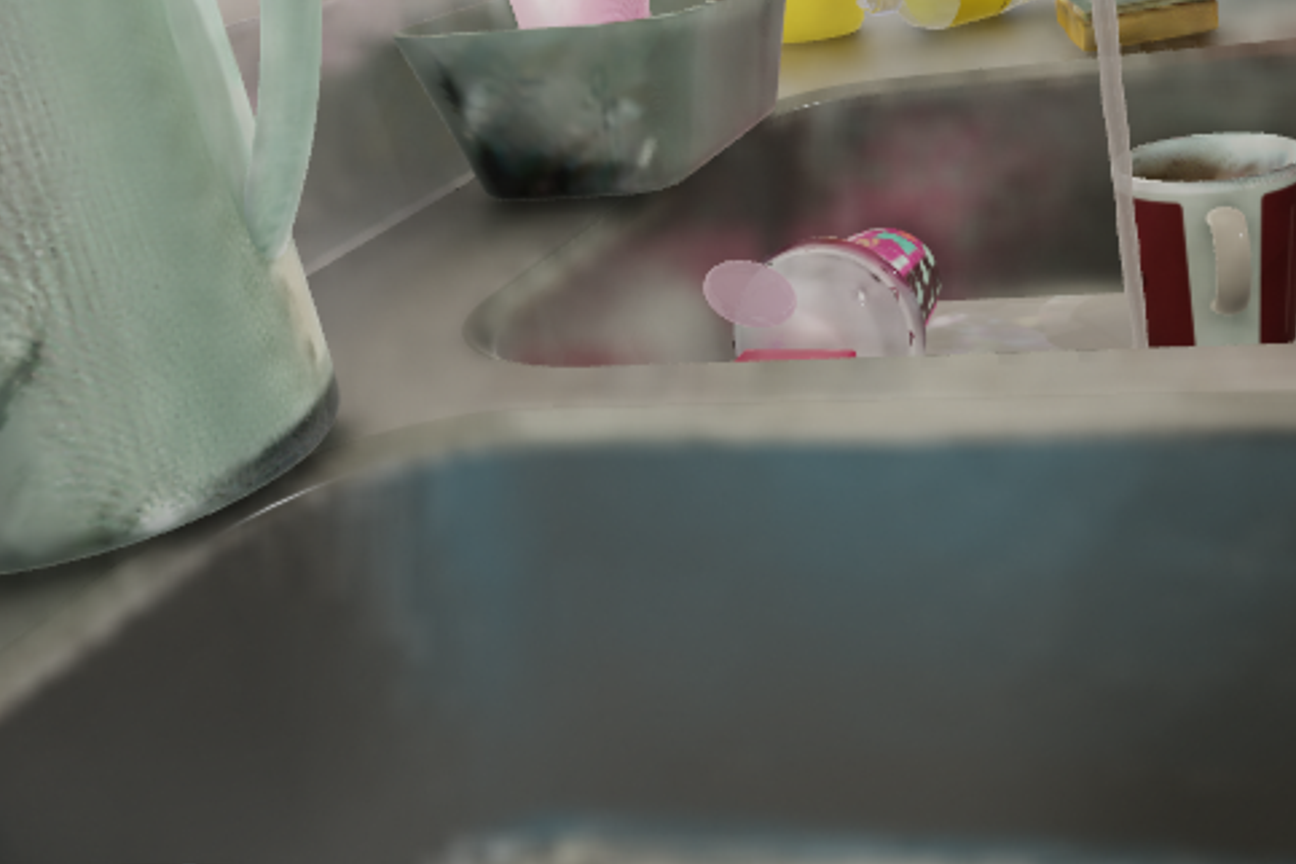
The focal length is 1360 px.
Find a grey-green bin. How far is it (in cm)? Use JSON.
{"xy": [701, 49], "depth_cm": 56.5}
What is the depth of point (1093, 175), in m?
0.718
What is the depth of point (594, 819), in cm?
38.6
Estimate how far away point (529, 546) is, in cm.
36.4
